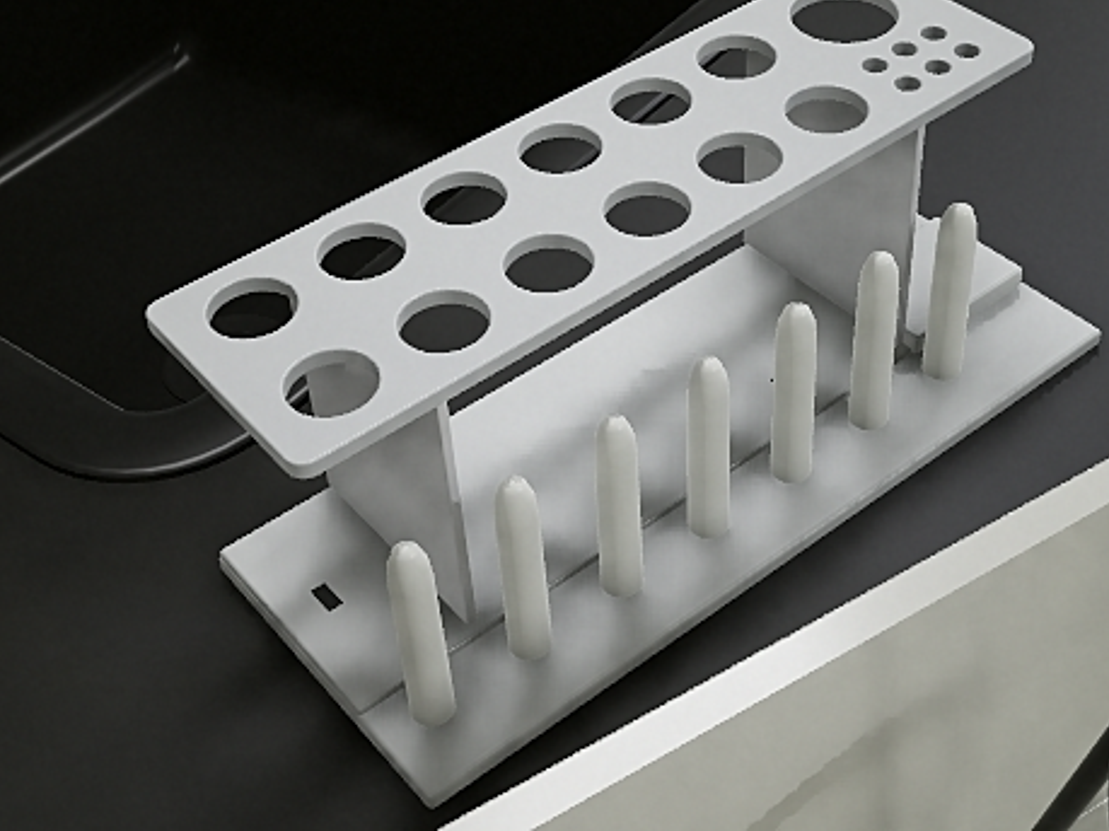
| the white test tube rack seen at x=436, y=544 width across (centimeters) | 13.6 |
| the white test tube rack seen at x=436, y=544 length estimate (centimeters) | 25.6 |
